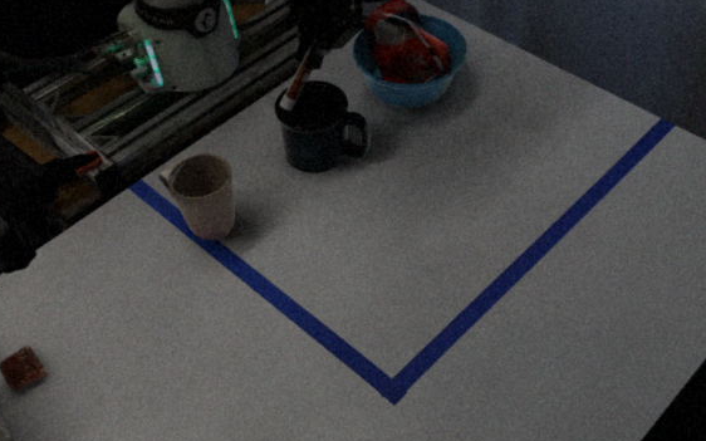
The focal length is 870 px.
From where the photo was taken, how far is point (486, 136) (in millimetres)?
1308

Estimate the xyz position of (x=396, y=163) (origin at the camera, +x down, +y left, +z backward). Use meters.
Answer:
(-0.083, -0.064, -1.278)

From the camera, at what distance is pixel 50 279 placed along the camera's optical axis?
1.166 meters

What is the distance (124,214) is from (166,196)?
0.063 meters

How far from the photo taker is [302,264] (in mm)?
1162

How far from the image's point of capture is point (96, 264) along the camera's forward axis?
3.868ft

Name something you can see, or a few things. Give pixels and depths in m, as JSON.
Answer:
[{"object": "beige cup", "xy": [214, 215], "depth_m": 1.144}, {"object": "dark cup", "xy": [327, 126], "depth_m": 1.204}]

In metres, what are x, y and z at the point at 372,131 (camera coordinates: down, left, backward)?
(-0.136, -0.030, -1.327)

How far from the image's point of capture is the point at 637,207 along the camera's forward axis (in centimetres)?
119.9

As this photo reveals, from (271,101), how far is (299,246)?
30.7 cm

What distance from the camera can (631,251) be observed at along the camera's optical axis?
3.770 feet

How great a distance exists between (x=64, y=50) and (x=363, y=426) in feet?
2.639

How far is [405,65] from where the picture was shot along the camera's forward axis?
4.329ft

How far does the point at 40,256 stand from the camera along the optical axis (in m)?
1.193

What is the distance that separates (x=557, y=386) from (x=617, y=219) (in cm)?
28.4

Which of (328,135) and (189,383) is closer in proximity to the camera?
(189,383)

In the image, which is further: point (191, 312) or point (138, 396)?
point (191, 312)

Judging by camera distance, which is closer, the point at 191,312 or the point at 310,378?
the point at 310,378
